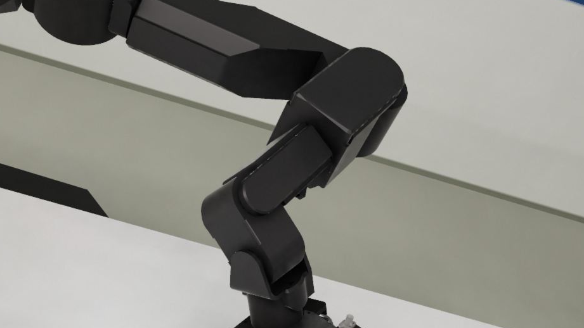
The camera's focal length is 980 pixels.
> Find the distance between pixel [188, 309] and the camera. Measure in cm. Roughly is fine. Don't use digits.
one hundred eighteen centimetres
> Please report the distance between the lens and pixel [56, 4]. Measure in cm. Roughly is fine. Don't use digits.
one hundred fourteen centimetres
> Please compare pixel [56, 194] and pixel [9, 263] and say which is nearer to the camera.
pixel [9, 263]
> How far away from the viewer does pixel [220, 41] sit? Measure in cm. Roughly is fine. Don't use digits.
one hundred fifteen centimetres
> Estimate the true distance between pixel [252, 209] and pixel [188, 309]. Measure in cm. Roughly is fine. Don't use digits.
twenty-five centimetres
